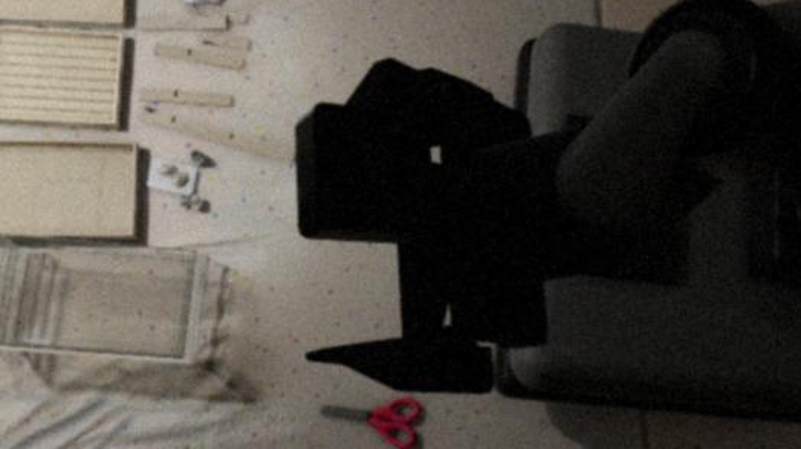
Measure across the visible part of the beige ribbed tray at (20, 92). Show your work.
Real span ≈ 13.5 cm
Edge pixels: (27, 124), (33, 27)
Apparent span = sqrt((33 - 27)^2 + (124 - 27)^2) = 97 px
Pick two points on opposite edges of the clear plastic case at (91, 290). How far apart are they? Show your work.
Real span ≈ 14.1 cm
Edge pixels: (86, 355), (96, 241)
Apparent span = sqrt((96 - 86)^2 + (355 - 241)^2) = 114 px
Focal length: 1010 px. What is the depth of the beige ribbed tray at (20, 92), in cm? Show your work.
Depth = focal length * real span / apparent span = 1010 * 13.5 / 97 = 140.6 cm
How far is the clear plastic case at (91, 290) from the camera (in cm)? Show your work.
Depth = focal length * real span / apparent span = 1010 * 14.1 / 114 = 124.9 cm
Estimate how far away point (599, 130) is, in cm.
35.2
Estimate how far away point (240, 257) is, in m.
1.360
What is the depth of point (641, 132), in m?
0.342
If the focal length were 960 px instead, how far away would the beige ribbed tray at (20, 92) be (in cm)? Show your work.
Depth = focal length * real span / apparent span = 960 * 13.5 / 97 = 133.6 cm
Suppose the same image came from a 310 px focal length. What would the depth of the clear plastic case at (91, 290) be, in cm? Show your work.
Depth = focal length * real span / apparent span = 310 * 14.1 / 114 = 38.3 cm
